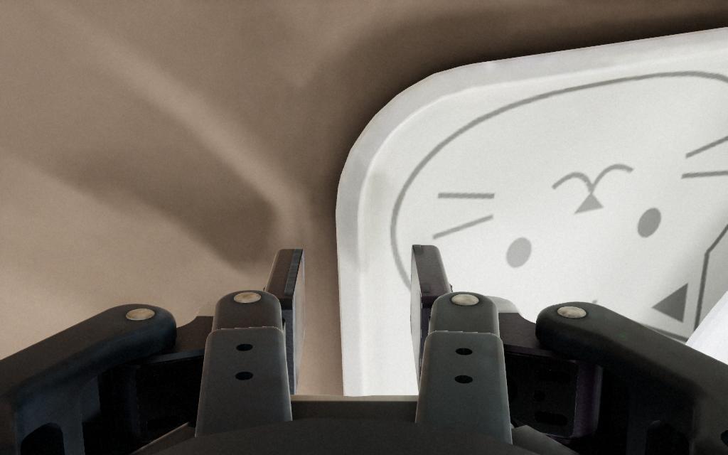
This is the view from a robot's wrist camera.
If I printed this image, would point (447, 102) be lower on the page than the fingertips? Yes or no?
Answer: No.
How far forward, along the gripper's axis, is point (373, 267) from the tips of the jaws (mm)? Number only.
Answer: 11
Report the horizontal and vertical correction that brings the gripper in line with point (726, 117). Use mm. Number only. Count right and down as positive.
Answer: +99, -34
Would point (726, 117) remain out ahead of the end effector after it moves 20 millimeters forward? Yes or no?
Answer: Yes.
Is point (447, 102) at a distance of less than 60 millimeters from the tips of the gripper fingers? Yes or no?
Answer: Yes.
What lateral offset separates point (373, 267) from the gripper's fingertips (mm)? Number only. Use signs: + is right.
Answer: +4
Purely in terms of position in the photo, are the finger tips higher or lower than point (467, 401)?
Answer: Higher.
